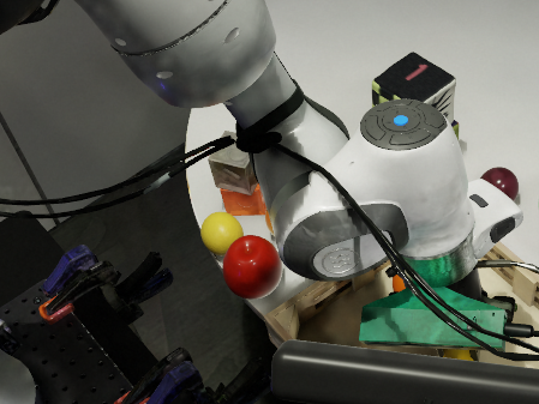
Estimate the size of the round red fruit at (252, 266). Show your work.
True size ~ 8.0 cm
Opposite edges: (252, 234), (252, 299)
Size in the image = 299 - 234 = 65 px
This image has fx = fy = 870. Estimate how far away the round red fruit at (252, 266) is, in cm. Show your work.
Depth = focal length * true size / size in the image = 870 * 8.0 / 65 = 107.1 cm
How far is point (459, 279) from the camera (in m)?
0.817
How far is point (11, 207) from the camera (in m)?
2.085
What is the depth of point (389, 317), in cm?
81.4
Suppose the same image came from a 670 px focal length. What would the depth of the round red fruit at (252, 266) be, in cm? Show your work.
Depth = focal length * true size / size in the image = 670 * 8.0 / 65 = 82.5 cm
